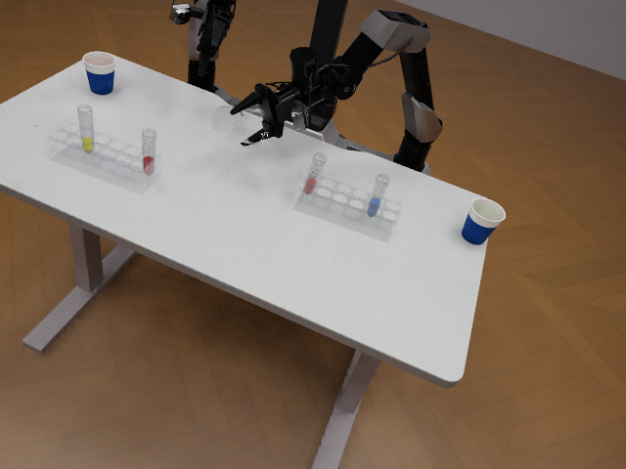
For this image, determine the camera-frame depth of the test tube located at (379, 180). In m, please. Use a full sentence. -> Looking through the camera, the test tube located at (379, 180) is about 1.11 metres away.
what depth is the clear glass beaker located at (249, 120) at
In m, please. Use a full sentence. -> The distance between the camera and the clear glass beaker located at (249, 120) comes out to 1.15 metres.
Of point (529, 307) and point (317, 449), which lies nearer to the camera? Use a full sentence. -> Measured from the camera, the closer of point (529, 307) and point (317, 449) is point (317, 449).
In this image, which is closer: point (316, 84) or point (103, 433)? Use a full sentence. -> Of point (316, 84) and point (103, 433), nearest the camera position is point (316, 84).
